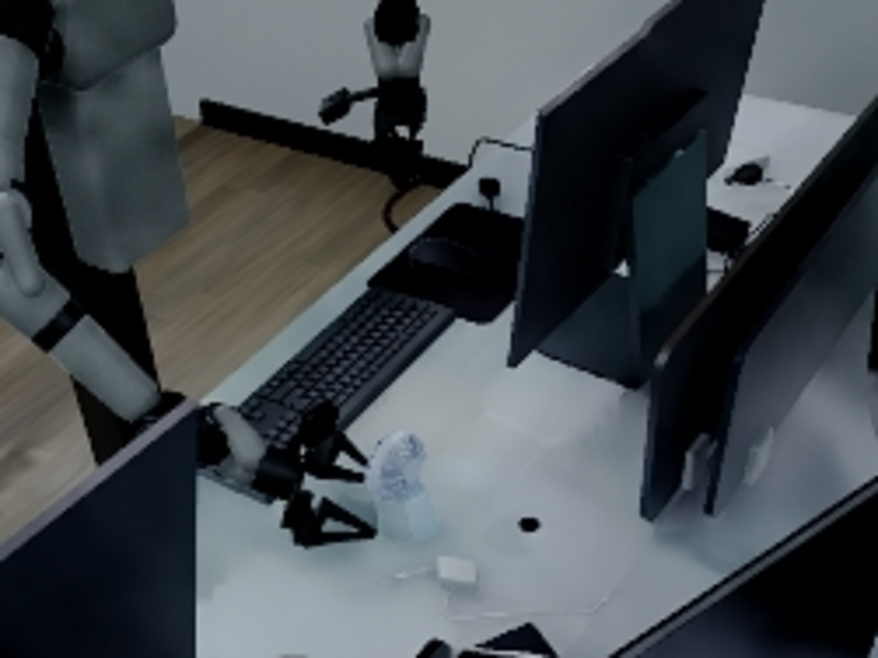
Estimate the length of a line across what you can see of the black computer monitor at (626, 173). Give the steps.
Actual span ≈ 46.2 cm
Endpoints: (587, 370), (661, 7)
Apparent span = √((661 − 587)² + (370 − 7)²) = 370 px
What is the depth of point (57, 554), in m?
0.844
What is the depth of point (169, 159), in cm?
168.9
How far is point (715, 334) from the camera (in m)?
1.288
